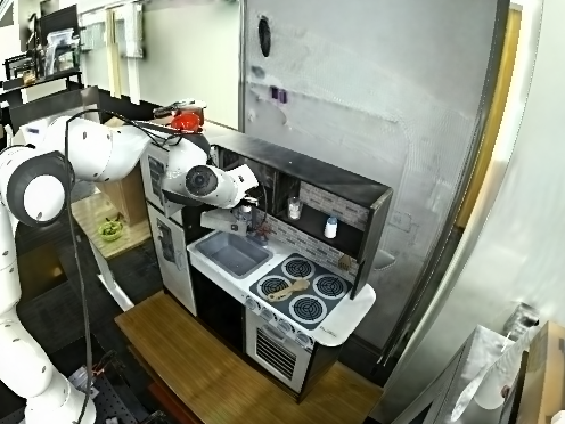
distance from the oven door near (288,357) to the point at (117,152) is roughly thirty-five inches
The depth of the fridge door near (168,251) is fifty-two inches.
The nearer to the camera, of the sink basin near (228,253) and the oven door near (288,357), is the oven door.
